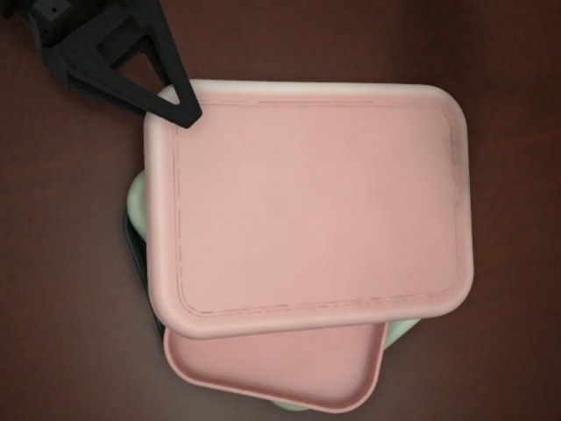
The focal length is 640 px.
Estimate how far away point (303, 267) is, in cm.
42.2
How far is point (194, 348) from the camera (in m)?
0.49
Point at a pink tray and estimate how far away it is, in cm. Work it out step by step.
Location: (256, 228)
Edge pixels: (302, 82), (312, 329)
Size in pixels = sqrt((312 - 302)^2 + (329 - 82)^2) = 247 px
Actual size: about 16.4 cm
Depth = focal length * actual size / size in pixels = 640 * 16.4 / 247 = 42.5 cm
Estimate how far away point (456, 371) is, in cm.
55.7
